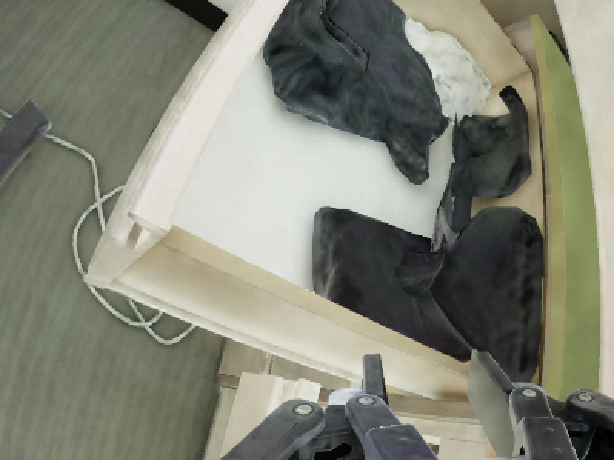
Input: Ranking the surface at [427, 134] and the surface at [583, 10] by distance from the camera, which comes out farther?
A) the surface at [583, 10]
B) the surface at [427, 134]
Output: B)
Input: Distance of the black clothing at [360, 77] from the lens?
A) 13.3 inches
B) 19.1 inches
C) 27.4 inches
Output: B)
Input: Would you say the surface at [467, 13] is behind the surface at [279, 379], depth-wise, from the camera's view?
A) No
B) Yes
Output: B)
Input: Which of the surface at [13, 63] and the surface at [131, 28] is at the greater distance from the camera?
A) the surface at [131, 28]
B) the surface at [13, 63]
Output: A)
